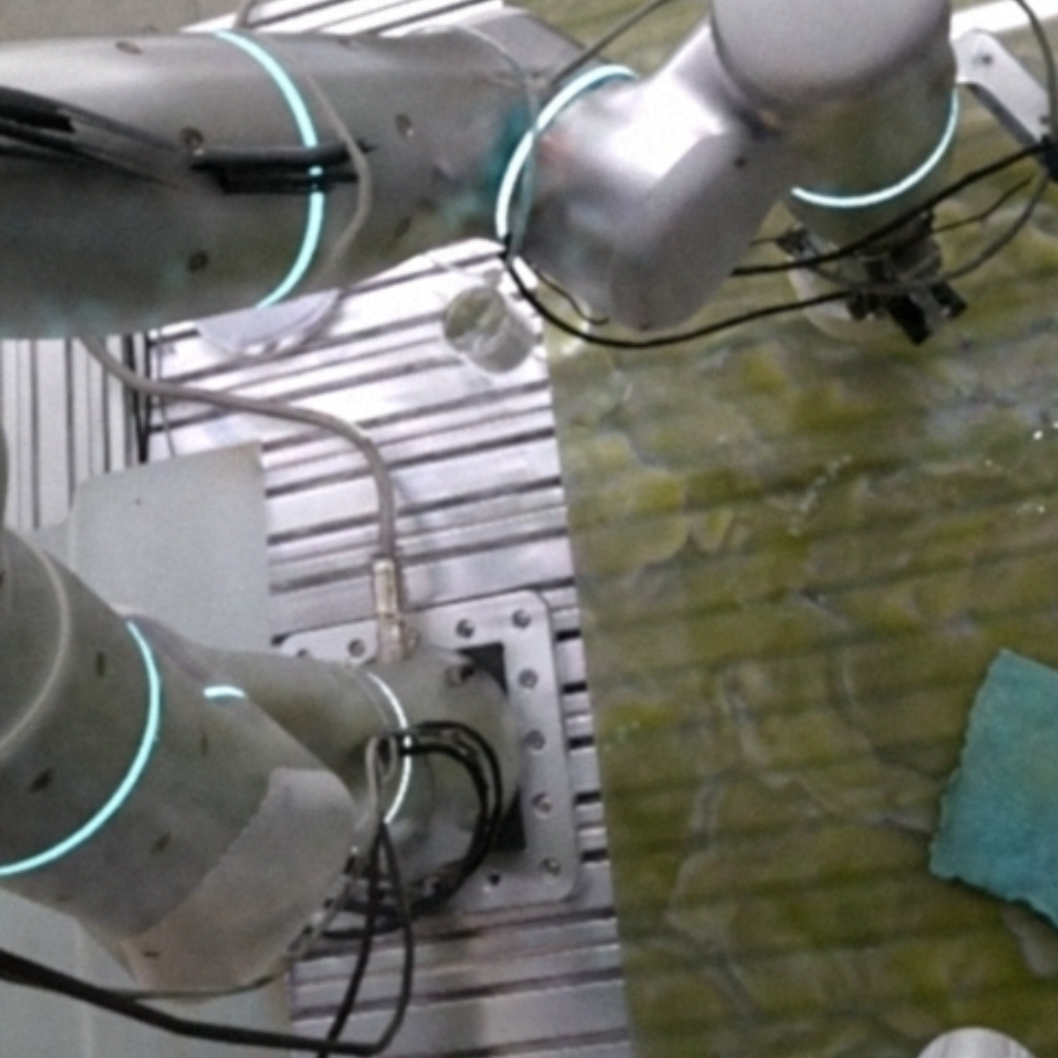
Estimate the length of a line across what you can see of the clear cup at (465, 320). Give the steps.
Physical span ≈ 9.5 cm
Edges: (424, 309), (536, 341)
Span in the image = √((536 - 424)² + (341 - 309)²) = 116 px
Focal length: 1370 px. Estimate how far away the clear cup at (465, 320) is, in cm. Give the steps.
Distance from the camera = focal length × physical span / span in the image = 1370 × 9.5 / 116 = 112.2 cm
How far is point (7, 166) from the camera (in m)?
0.39
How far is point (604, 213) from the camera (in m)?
0.58
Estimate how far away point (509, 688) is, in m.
1.03
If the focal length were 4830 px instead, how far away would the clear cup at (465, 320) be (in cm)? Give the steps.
Distance from the camera = focal length × physical span / span in the image = 4830 × 9.5 / 116 = 395.6 cm
